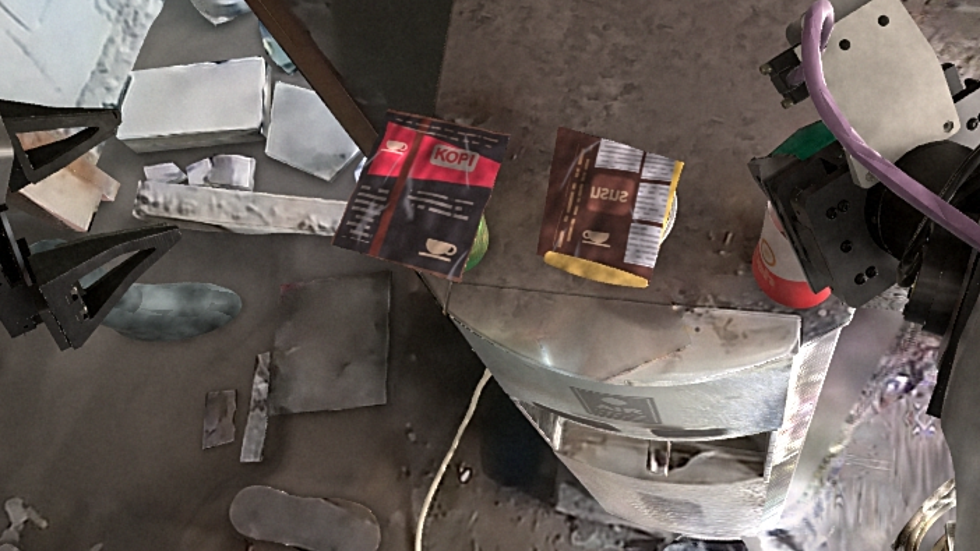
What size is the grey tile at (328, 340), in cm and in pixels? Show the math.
True span ≈ 25.1 cm
Endpoints: (325, 411), (331, 277)
Span in pixels = √((331 - 325)² + (411 - 277)²) = 134 px
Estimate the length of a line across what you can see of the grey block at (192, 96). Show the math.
True span ≈ 18.4 cm
Endpoints: (189, 64), (197, 146)
Span in pixels = √((197 - 189)² + (146 - 64)²) = 82 px
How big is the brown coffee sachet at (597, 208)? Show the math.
True span ≈ 7.1 cm
Endpoints: (547, 194), (664, 227)
Span in pixels = √((664 - 547)² + (227 - 194)²) = 122 px
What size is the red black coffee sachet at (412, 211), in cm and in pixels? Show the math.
True span ≈ 9.8 cm
Endpoints: (396, 263), (443, 119)
Span in pixels = √((443 - 396)² + (263 - 119)²) = 151 px
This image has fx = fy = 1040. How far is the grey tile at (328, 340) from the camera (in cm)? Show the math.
Distance from the camera = focal length · true span / span in pixels = 1040 · 25.1 / 134 = 194.8 cm
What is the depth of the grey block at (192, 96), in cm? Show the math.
Distance from the camera = focal length · true span / span in pixels = 1040 · 18.4 / 82 = 233.4 cm
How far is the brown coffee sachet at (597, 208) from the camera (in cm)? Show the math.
Distance from the camera = focal length · true span / span in pixels = 1040 · 7.1 / 122 = 60.5 cm
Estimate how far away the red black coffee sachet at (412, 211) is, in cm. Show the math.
Distance from the camera = focal length · true span / span in pixels = 1040 · 9.8 / 151 = 67.5 cm
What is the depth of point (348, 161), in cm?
210.5
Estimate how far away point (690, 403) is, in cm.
71.7
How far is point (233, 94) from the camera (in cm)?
218.6
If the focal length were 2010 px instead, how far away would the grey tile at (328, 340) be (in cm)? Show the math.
Distance from the camera = focal length · true span / span in pixels = 2010 · 25.1 / 134 = 376.5 cm
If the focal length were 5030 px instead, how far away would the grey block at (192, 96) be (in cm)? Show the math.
Distance from the camera = focal length · true span / span in pixels = 5030 · 18.4 / 82 = 1128.7 cm
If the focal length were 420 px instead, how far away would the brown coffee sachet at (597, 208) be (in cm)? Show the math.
Distance from the camera = focal length · true span / span in pixels = 420 · 7.1 / 122 = 24.4 cm
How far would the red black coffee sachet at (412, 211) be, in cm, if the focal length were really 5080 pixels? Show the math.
Distance from the camera = focal length · true span / span in pixels = 5080 · 9.8 / 151 = 329.7 cm
